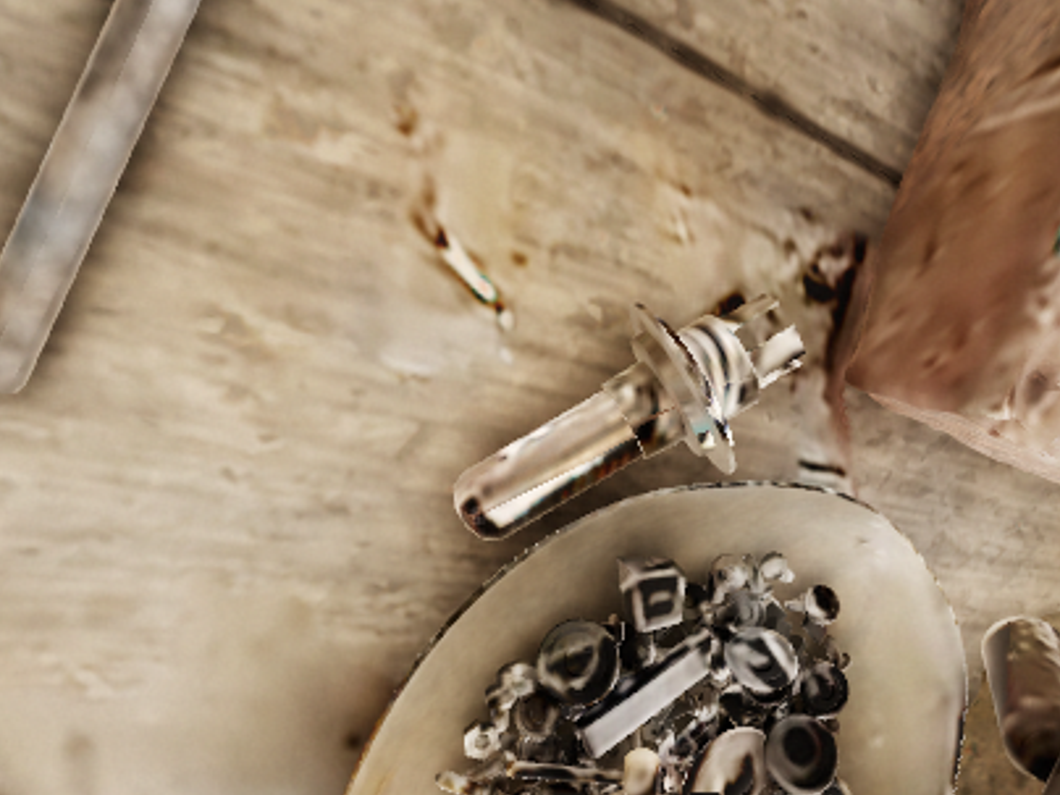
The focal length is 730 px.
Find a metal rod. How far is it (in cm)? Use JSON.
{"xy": [40, 282], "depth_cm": 11.1}
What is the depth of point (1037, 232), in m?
0.152
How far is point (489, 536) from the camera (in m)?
0.151
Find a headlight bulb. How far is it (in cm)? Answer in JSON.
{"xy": [714, 368], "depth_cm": 14.7}
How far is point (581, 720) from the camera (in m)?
0.178
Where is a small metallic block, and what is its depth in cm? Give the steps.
Pixel: (665, 591)
Edges: (622, 595), (684, 588)
Apparent size = sqrt((684 - 622)^2 + (595 - 588)^2) = 62 px
Physical size ≈ 1.6 cm
Depth = focal length * physical size / apparent size = 730 * 1.6 / 62 = 18.8 cm
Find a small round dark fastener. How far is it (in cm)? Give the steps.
Pixel: (804, 749)
Edges: (764, 755), (836, 755)
Apparent size = 836 - 764 = 72 px
Physical size ≈ 2.2 cm
Depth = focal length * physical size / apparent size = 730 * 2.2 / 72 = 22.3 cm
